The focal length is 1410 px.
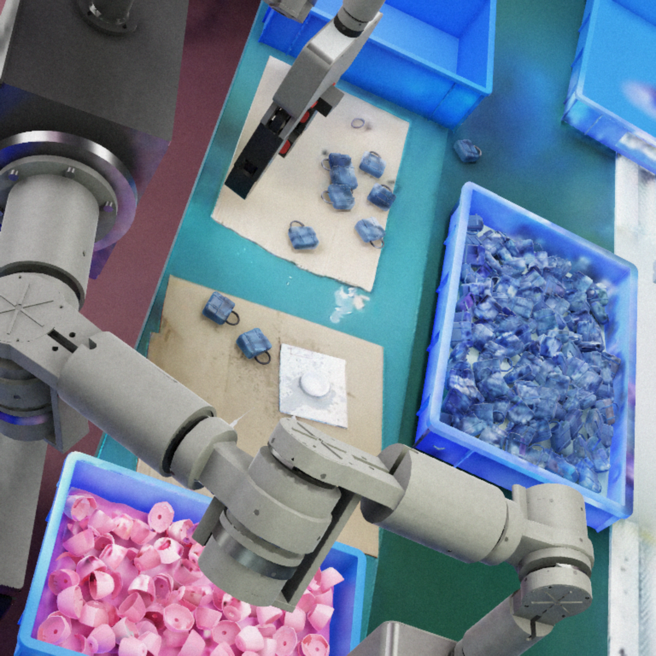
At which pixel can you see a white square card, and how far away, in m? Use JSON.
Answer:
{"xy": [336, 398], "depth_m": 2.010}

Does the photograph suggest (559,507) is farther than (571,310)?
No

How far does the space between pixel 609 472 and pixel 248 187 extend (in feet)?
2.327

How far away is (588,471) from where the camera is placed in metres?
2.111

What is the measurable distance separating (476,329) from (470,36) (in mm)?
722

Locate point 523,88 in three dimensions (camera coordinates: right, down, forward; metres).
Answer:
(0.381, -0.468, 2.748)

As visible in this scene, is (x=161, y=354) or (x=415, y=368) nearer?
(x=161, y=354)

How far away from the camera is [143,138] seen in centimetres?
144.2

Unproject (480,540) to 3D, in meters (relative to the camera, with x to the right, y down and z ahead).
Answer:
(0.131, 0.182, 1.206)

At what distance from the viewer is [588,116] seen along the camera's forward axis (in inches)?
106.61

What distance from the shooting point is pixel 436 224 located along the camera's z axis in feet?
7.834

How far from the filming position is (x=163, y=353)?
192.2cm

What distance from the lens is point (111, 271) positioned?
9.646 ft

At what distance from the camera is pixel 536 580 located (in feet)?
4.069

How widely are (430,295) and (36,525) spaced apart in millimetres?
833

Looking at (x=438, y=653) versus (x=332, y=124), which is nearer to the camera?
(x=438, y=653)

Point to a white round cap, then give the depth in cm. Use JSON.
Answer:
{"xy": [312, 379], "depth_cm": 199.7}

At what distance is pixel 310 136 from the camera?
2329 millimetres

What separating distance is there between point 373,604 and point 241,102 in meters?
0.880
